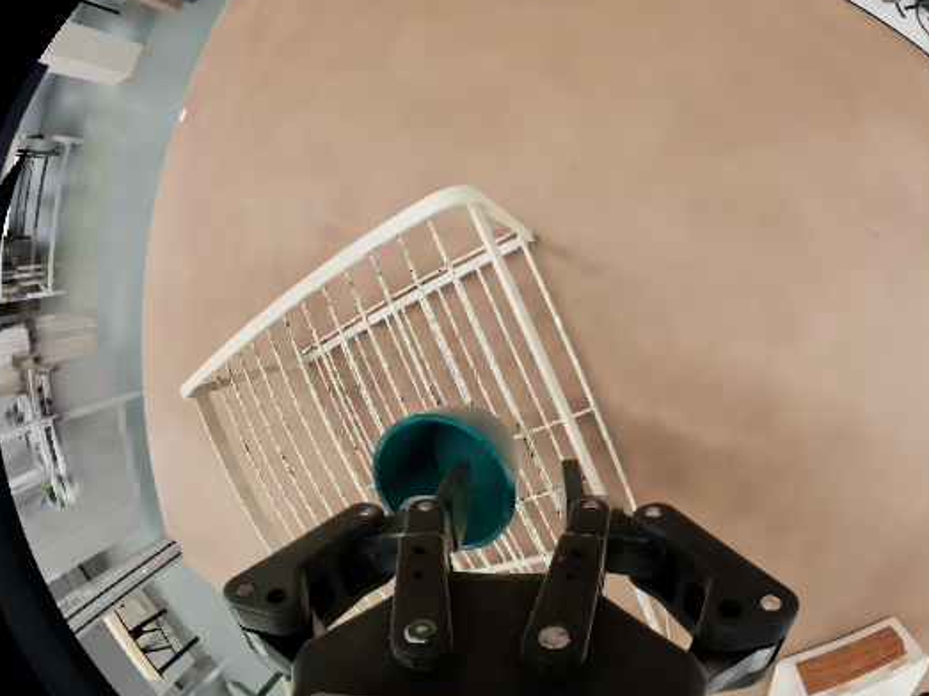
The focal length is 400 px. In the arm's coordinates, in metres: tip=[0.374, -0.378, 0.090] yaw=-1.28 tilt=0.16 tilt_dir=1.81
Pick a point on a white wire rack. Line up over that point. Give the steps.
White wire rack: at (441, 203)
Going straight down, the gripper lands at: (518, 475)
Offset right in the image: about -0.030 m
Offset up in the image: about 0.119 m
Image right, in the arm's axes = (cos(yaw), sin(yaw)) = (cos(-1.28), sin(-1.28)) = (0.287, -0.958)
Image up, in the arm's axes = (-sin(yaw), cos(yaw)) = (0.958, 0.287)
Move = offset right * image right + offset up * image up = -0.030 * (0.287, -0.958) + 0.119 * (0.958, 0.287) = (0.105, 0.063) m
Goal = tip + move = (0.374, -0.378) + (0.105, 0.063) = (0.479, -0.315) m
Length of the move = sqrt(0.105^2 + 0.063^2) = 0.122 m
Lined up to begin with (within 0.02 m)? 0.122 >= 0.02, so no
